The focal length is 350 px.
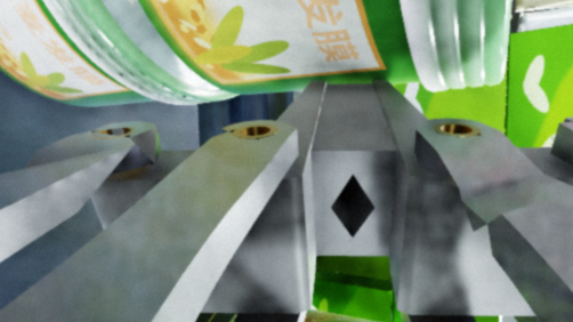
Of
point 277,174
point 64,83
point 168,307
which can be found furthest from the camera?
point 64,83

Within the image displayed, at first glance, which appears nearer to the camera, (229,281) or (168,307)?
(168,307)

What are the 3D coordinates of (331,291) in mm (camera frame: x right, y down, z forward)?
(42, 120, 306)

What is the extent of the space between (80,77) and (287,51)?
0.097m

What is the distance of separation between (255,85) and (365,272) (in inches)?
8.69

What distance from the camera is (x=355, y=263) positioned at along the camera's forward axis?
29.2cm

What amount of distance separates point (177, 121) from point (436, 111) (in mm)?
186

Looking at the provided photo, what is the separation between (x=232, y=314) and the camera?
191mm

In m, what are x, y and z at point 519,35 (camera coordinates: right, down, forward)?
(0.159, -0.084, 0.224)

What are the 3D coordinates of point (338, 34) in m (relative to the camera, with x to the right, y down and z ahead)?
(0.013, -0.030, 0.086)

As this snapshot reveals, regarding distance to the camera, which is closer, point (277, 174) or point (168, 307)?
point (168, 307)

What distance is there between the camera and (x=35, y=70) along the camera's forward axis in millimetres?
160

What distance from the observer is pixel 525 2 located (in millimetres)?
1292

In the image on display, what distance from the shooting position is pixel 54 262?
186mm

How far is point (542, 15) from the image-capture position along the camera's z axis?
4.279 ft

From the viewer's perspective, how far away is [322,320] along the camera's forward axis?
0.611 ft

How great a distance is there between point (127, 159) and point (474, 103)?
0.251m

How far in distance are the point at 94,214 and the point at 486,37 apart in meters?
0.203

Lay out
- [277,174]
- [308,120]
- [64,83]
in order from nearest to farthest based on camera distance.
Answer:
1. [277,174]
2. [308,120]
3. [64,83]

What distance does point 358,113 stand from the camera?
7.5 cm

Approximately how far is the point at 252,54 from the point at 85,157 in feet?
0.219

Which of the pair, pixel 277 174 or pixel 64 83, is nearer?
pixel 277 174

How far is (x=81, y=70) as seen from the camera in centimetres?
14.6
